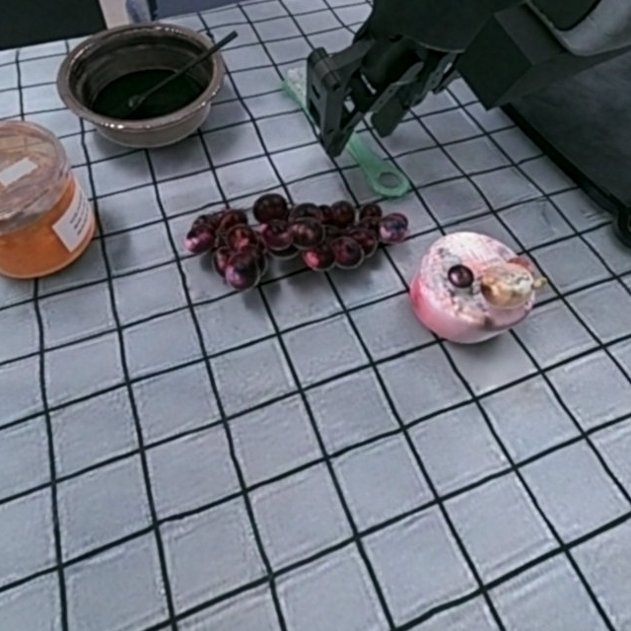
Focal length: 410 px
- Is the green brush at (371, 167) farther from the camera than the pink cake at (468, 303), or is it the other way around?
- the green brush
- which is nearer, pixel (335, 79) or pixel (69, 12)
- pixel (335, 79)
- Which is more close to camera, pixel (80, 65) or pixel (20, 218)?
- pixel (20, 218)
